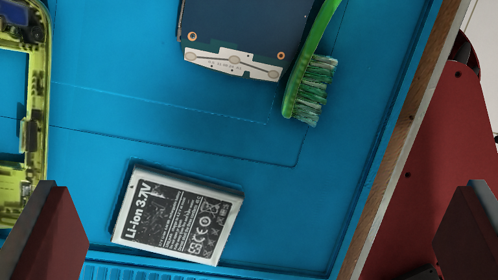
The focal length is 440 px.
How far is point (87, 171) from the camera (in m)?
0.208
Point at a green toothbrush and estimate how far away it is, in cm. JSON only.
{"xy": [308, 98], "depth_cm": 19.6}
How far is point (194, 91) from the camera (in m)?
0.200
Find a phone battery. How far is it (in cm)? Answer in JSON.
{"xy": [161, 198], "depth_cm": 21.2}
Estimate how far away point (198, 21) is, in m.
0.185
